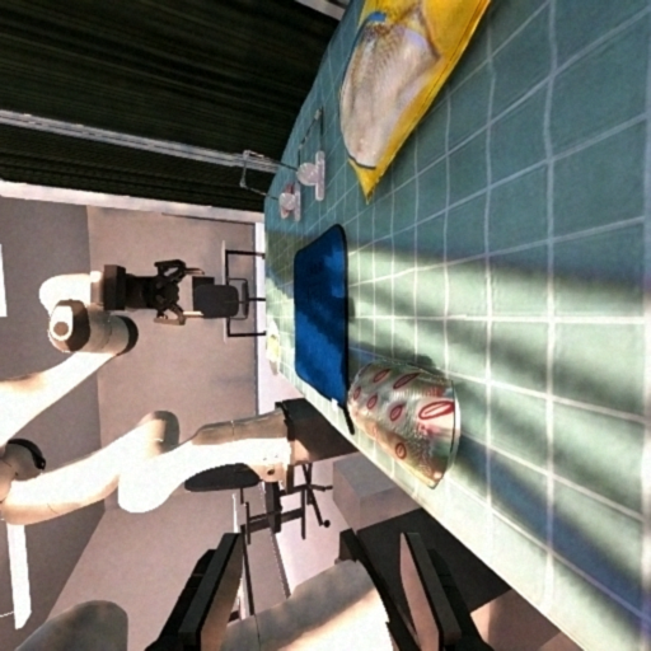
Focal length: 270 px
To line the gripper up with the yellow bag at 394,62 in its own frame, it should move 5.9 cm to the right and 30.7 cm up.
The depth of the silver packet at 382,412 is 26.2 cm.
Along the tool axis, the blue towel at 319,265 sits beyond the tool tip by 39.8 cm.
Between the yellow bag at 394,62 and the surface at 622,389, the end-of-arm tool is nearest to the surface at 622,389.
